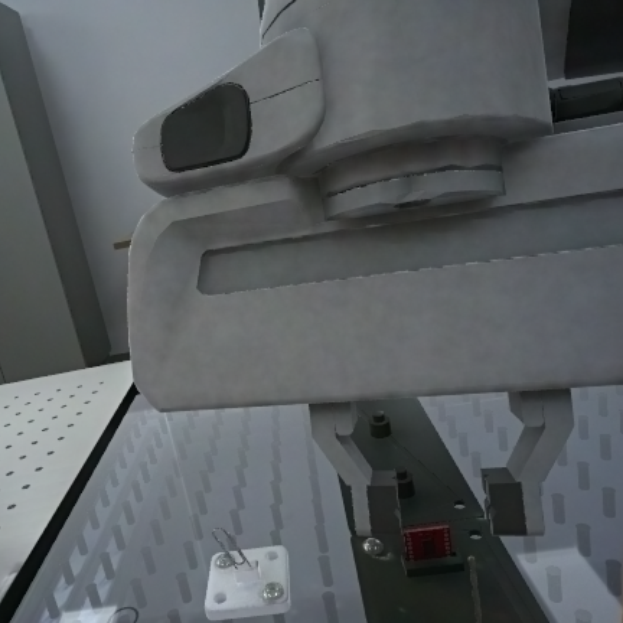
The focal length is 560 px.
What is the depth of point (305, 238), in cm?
18.5
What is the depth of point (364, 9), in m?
0.152
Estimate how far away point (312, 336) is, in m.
0.181
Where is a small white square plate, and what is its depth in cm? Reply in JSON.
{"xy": [234, 596], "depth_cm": 26.7}
